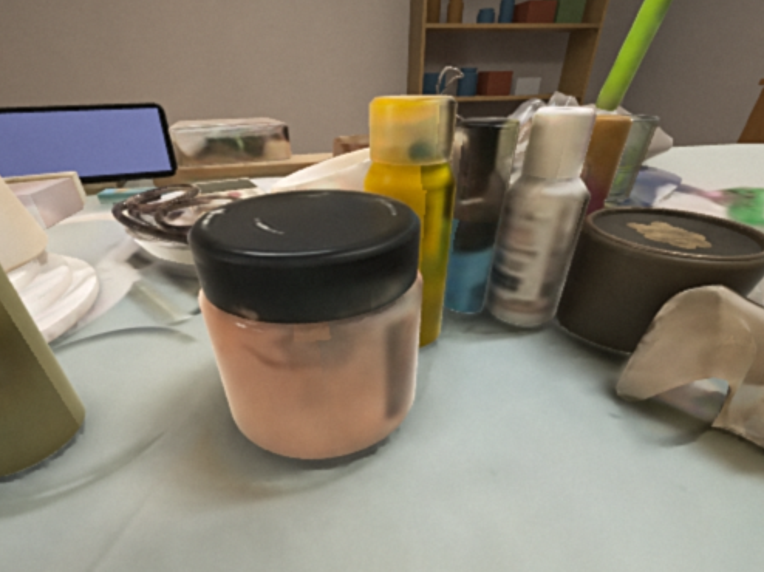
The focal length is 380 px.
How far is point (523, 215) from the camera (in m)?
0.162
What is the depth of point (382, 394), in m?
0.114
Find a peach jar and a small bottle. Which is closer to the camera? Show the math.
Peach jar: at (306, 416), depth ≈ 10.9 cm
Small bottle: at (543, 231), depth ≈ 16.1 cm
Comparison: 10.9 < 16.1
Closer to the camera: peach jar
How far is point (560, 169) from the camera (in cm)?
15.3
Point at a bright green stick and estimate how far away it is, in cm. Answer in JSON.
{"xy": [654, 10], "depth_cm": 18.8}
